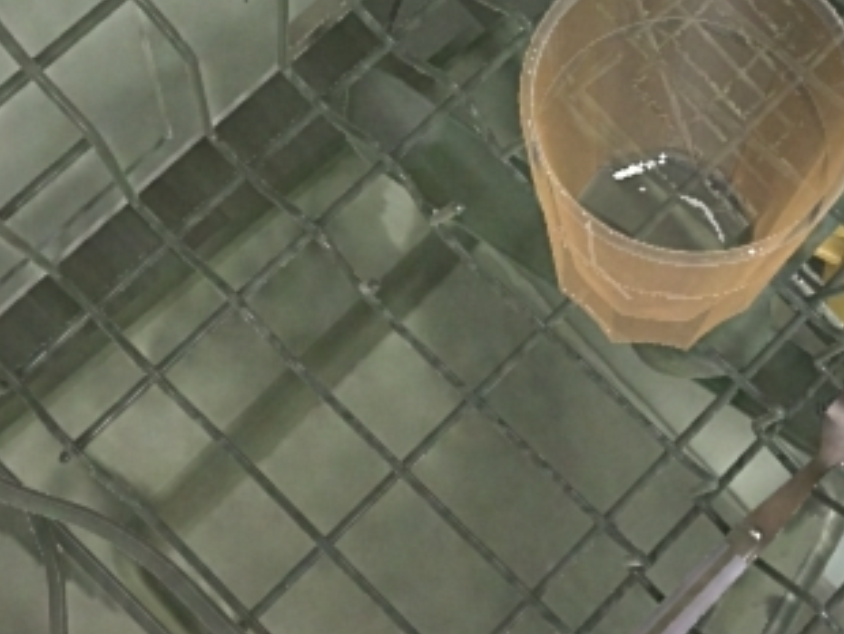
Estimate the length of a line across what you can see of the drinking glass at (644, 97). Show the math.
Physical span ≈ 8.4 cm
Opposite edges: (552, 5), (794, 247)
Span in the image = √((794 - 552)² + (247 - 5)²) = 342 px
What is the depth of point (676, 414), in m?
0.809
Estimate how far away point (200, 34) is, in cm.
72.6
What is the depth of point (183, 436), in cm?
62.8
